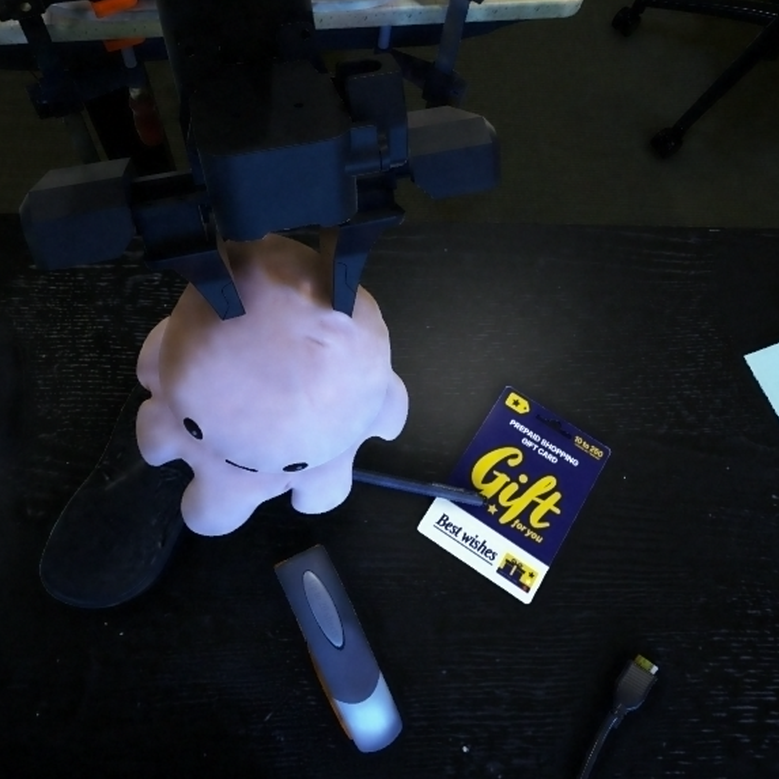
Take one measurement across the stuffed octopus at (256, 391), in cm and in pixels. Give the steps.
Physical span: about 12.7 cm
Edges: (167, 318), (352, 470)
Span in pixels = sqrt((352 - 167)^2 + (470 - 318)^2) = 239 px
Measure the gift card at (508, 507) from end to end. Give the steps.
Physical span: about 13.3 cm
Edges: (471, 567), (564, 420)
Span in pixels = sqrt((564 - 471)^2 + (567 - 420)^2) = 174 px
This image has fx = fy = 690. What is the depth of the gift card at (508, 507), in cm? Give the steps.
Depth = focal length * physical span / span in pixels = 690 * 13.3 / 174 = 52.7 cm
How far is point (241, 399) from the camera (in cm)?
30.0
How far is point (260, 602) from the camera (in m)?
0.463
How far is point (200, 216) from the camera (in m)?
0.269
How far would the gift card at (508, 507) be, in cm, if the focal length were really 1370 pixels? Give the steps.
Depth = focal length * physical span / span in pixels = 1370 * 13.3 / 174 = 104.7 cm
